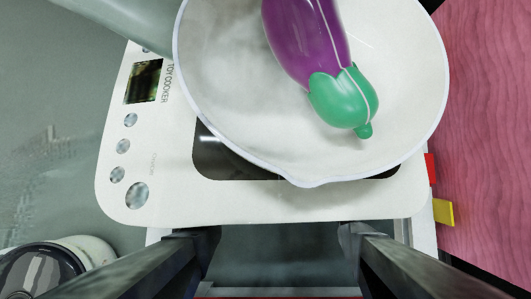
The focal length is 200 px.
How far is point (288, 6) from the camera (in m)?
0.083
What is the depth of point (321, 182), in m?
0.068
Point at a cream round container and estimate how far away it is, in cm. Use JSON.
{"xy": [84, 245], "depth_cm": 24.3}
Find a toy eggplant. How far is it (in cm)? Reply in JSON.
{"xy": [307, 54], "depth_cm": 8.4}
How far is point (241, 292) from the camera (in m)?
0.252
